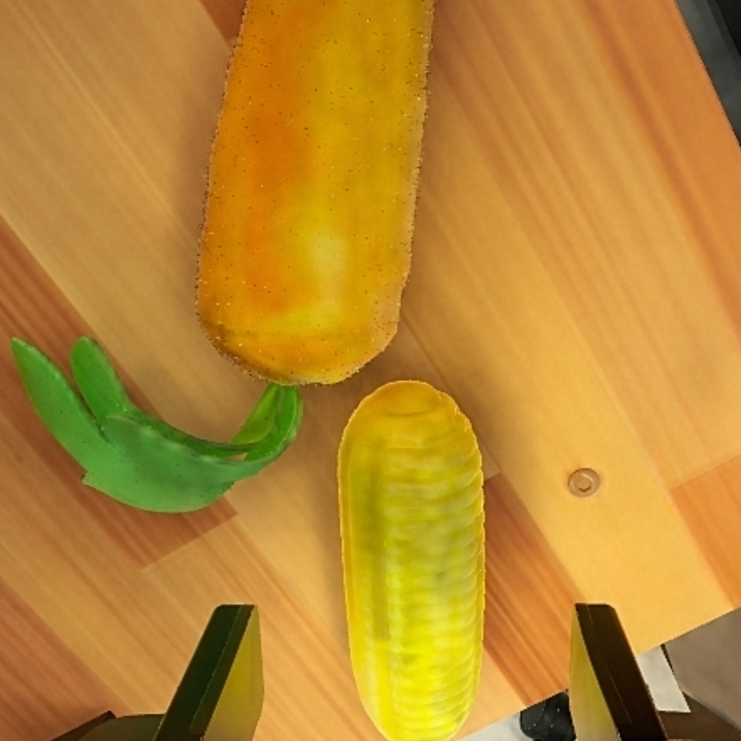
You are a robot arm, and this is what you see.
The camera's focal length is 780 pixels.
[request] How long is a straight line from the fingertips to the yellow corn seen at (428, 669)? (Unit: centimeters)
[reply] About 2.3 cm
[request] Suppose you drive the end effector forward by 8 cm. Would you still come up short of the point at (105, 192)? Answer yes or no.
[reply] No
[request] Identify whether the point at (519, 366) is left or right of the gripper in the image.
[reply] Right
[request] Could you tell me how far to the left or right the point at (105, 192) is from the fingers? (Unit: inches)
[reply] 2.5 in left
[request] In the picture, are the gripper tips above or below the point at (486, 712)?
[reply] Above
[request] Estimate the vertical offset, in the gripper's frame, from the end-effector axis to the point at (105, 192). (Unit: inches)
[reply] 3.1 in up
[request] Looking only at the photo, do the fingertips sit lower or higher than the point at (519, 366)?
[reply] Lower
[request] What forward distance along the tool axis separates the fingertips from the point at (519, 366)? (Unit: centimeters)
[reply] About 4.0 cm
